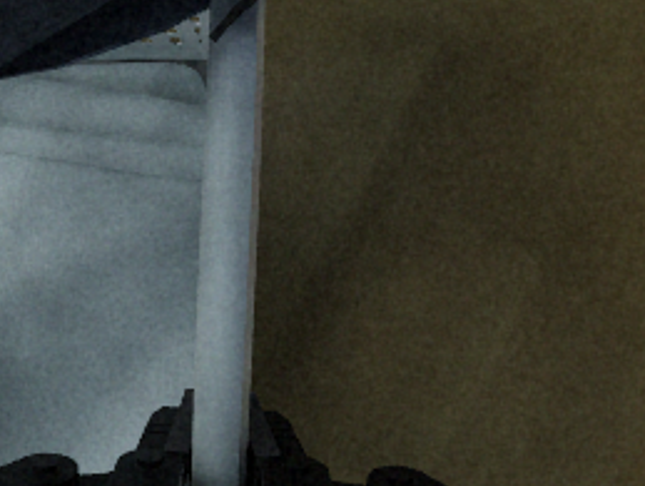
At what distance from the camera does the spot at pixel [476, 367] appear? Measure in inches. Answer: 17.1in or so.
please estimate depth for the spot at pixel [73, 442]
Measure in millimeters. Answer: It's roughly 249mm from the lens.
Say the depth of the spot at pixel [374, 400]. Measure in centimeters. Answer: 42.8cm.
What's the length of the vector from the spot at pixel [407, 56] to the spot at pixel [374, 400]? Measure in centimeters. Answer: roughly 24.3cm
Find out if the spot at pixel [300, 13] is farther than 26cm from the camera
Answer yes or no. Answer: Yes.
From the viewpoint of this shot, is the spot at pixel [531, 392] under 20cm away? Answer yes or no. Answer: No.
